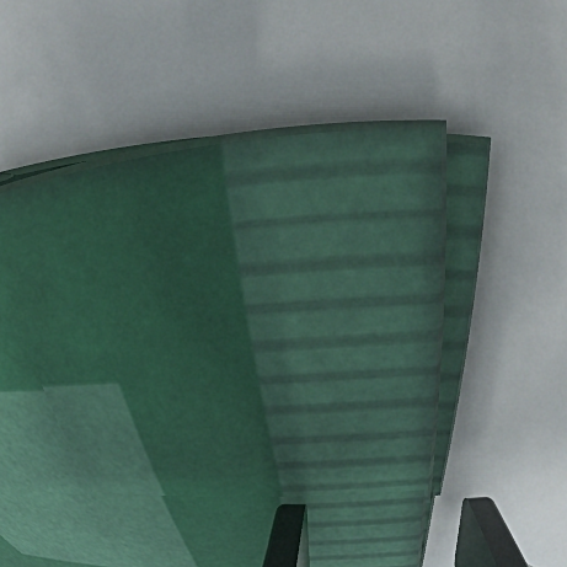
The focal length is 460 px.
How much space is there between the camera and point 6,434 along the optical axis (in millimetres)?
94

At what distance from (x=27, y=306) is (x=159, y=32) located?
2.12 inches

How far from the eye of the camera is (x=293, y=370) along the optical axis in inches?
3.11

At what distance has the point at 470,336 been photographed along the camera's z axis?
83mm

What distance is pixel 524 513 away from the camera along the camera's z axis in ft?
0.33

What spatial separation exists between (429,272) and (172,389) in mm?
50

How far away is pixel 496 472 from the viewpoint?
3.78 inches

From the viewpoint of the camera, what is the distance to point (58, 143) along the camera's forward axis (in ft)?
0.25

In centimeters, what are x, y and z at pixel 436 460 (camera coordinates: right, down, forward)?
(3.2, 3.7, 8.9)

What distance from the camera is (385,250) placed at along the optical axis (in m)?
0.07

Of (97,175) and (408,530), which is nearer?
(97,175)

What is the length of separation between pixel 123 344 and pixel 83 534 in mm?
68

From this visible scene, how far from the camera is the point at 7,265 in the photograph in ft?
0.25

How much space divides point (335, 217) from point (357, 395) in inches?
1.28

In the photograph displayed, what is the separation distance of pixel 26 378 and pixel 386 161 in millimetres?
81

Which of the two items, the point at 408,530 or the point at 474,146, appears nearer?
the point at 474,146

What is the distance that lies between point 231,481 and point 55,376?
4.3 cm

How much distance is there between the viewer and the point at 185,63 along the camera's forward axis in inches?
2.74

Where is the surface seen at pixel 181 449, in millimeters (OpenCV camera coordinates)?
(-22, 33, 89)

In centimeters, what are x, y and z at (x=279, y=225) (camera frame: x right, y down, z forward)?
(-0.1, -0.9, 6.9)

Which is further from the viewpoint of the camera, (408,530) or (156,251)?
(408,530)
